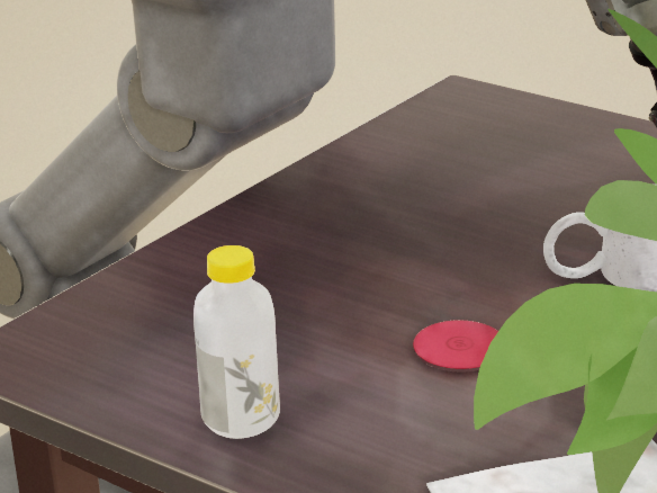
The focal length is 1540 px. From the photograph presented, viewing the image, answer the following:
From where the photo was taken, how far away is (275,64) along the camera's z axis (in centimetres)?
168.4

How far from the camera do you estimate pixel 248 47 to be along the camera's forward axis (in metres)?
1.639

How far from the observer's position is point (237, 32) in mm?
1624

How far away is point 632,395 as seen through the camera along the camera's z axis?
0.787 m

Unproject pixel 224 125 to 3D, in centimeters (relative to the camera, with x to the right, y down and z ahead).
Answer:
(-11.2, -13.1, 167.3)

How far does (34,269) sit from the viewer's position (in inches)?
78.22

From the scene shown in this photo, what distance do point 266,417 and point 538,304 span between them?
20.53 inches

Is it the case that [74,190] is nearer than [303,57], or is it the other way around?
[303,57]

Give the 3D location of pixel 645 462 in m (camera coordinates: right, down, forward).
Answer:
(0.267, 0.182, 1.295)

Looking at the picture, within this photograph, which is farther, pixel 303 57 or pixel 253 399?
pixel 303 57

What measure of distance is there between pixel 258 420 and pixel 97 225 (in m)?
0.630

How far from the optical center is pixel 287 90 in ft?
5.626

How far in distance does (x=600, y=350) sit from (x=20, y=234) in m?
1.276

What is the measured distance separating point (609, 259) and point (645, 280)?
0.044 meters

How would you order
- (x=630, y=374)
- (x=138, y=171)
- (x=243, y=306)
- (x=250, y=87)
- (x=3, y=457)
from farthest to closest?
1. (x=3, y=457)
2. (x=138, y=171)
3. (x=250, y=87)
4. (x=243, y=306)
5. (x=630, y=374)

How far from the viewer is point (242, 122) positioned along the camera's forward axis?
65.99 inches

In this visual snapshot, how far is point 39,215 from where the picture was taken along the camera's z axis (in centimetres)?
194.9
